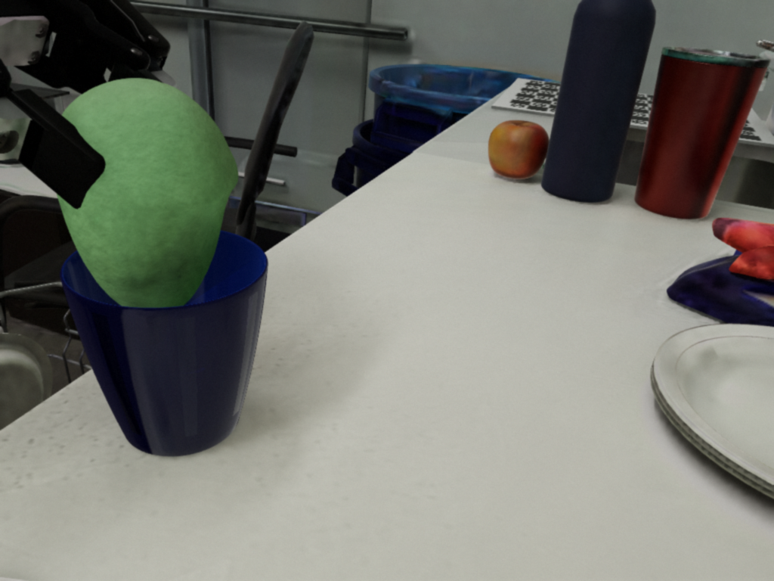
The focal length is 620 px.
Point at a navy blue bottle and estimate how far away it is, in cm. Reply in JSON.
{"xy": [626, 32], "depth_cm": 54.6}
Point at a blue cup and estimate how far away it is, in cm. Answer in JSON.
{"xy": [190, 365], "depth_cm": 23.1}
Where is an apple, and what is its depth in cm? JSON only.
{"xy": [526, 147], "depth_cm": 64.2}
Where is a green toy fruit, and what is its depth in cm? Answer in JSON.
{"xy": [187, 175], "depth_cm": 21.0}
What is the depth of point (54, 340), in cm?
188.2
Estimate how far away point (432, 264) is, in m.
0.459
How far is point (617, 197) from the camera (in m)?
0.646
